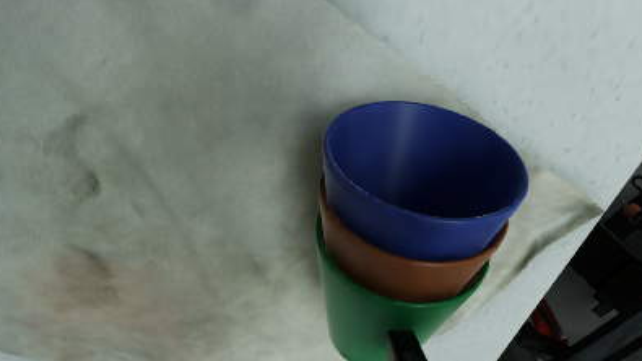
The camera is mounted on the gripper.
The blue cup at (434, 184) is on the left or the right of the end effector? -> right
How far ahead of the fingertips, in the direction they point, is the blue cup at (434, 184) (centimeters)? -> 3.5 centimeters
